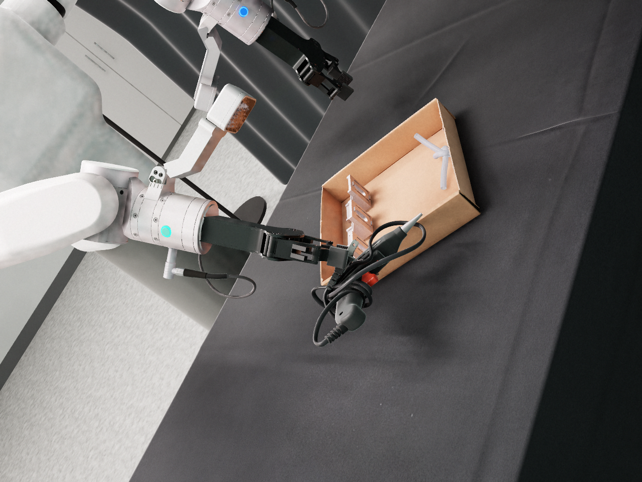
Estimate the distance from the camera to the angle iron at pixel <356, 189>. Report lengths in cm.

95.3

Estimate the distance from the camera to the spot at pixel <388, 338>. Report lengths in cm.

78.5

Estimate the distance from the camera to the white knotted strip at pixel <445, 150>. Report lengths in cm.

87.9

